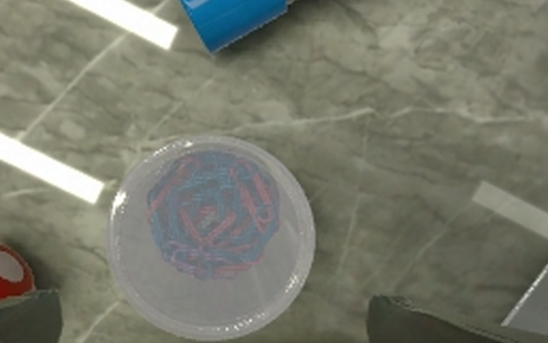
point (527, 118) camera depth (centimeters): 18
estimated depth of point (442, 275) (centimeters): 18
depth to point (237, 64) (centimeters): 16
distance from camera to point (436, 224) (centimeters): 18
